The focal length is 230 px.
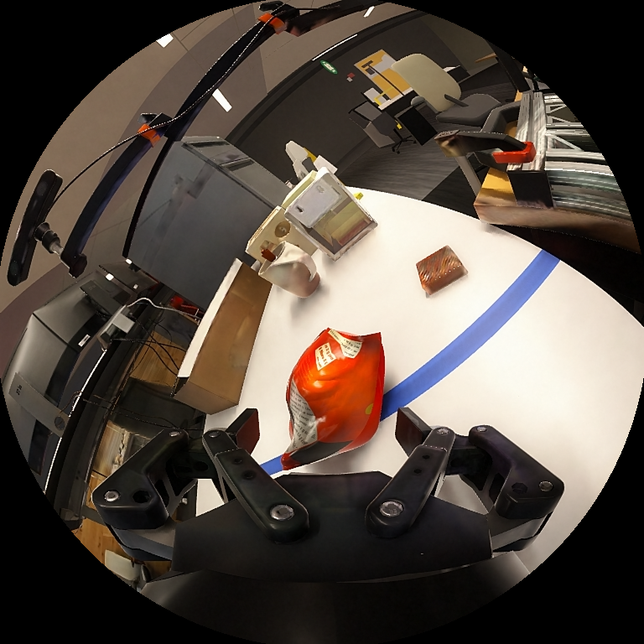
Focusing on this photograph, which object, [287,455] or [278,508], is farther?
[287,455]

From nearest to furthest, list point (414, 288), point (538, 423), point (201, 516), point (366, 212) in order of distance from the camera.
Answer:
point (201, 516) → point (538, 423) → point (414, 288) → point (366, 212)

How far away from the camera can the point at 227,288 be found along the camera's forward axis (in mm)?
554

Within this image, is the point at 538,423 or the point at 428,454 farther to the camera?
the point at 538,423

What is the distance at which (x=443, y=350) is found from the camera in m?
0.179

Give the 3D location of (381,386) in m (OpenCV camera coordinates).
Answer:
(0.051, 0.056, 0.185)

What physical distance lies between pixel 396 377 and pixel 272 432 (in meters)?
0.205

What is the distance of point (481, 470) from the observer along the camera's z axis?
0.071 m

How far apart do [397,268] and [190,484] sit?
0.994ft

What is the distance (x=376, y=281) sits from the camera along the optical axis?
0.305 meters

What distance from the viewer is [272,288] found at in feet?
2.223

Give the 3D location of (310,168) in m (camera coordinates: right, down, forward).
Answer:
(-0.081, -1.096, 1.345)

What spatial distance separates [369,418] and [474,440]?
115 mm

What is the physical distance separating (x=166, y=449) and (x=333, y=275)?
0.385 m

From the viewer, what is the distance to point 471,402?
0.448 ft

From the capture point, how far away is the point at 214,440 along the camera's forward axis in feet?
0.249

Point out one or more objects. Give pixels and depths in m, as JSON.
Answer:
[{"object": "small brown packet", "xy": [431, 278], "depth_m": 0.212}, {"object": "plastic box", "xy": [322, 225], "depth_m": 0.391}, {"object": "long cardboard box", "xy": [203, 365], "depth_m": 0.419}, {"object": "chair", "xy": [461, 108], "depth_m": 0.823}, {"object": "red snack bag", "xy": [335, 376], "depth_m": 0.169}]

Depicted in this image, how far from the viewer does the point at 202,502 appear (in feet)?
1.119
